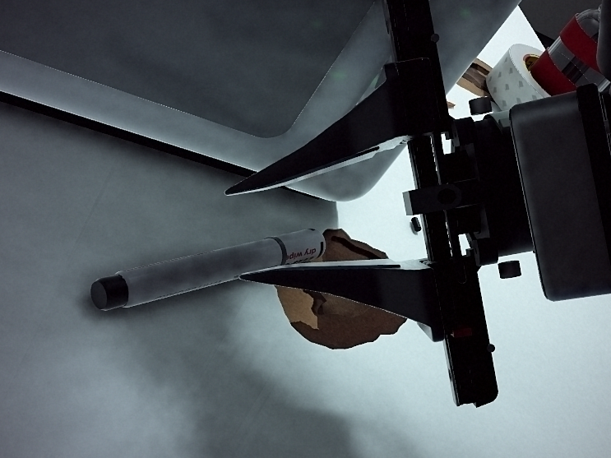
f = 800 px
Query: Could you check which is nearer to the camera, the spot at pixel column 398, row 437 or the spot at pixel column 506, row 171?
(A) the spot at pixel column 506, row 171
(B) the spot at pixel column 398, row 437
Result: (A) the spot at pixel column 506, row 171
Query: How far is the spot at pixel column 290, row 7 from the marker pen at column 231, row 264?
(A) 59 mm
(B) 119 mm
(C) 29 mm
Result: (B) 119 mm
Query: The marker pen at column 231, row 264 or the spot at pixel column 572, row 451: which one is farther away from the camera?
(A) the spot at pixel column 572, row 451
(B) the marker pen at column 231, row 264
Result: (A) the spot at pixel column 572, row 451
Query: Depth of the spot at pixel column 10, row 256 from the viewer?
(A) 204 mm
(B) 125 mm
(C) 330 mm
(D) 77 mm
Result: (C) 330 mm
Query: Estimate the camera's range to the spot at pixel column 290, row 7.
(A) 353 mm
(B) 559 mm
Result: (A) 353 mm
